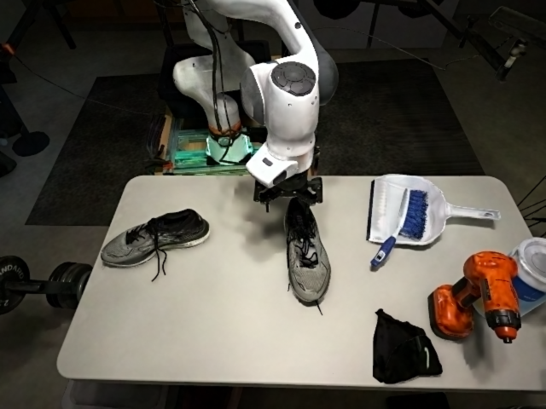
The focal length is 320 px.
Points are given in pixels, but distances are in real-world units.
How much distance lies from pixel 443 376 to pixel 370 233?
1.205 feet

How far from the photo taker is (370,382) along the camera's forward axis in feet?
2.28

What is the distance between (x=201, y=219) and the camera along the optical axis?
88.1 centimetres

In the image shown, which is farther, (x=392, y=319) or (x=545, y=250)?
(x=392, y=319)

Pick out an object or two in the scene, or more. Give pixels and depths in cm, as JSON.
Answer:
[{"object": "orange cordless drill", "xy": [444, 318], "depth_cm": 71.0}, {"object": "glossy black fabric", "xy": [414, 360], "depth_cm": 69.0}, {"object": "flat black cloth", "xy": [387, 332], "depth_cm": 74.8}]

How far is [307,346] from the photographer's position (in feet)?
2.43

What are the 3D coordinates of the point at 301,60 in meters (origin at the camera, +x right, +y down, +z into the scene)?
(0.050, -0.254, 0.565)

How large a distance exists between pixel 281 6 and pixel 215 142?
63.1 cm

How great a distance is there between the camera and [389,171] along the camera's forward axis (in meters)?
2.20

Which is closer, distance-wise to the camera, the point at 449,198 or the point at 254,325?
the point at 254,325

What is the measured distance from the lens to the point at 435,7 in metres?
1.07

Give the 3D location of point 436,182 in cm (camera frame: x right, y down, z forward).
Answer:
(51.9, -6.9, 102.2)

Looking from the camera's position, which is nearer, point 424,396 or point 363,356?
point 363,356

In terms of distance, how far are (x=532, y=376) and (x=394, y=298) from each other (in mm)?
309

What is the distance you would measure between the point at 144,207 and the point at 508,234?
1064mm

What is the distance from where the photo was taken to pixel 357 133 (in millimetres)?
2446

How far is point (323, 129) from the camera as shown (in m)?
2.49

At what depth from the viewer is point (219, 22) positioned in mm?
852
